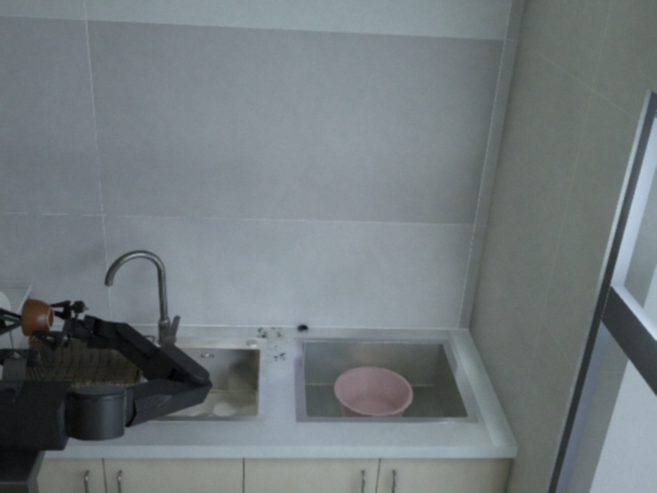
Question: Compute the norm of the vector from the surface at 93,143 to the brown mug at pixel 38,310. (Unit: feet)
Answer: 1.8 feet.

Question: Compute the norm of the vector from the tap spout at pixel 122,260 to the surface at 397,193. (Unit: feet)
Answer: 2.9 feet.

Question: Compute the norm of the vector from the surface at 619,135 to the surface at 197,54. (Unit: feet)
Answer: 3.9 feet.

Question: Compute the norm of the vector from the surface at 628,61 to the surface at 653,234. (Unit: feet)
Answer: 1.2 feet.

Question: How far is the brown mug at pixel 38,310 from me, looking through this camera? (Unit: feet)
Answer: 6.6 feet.

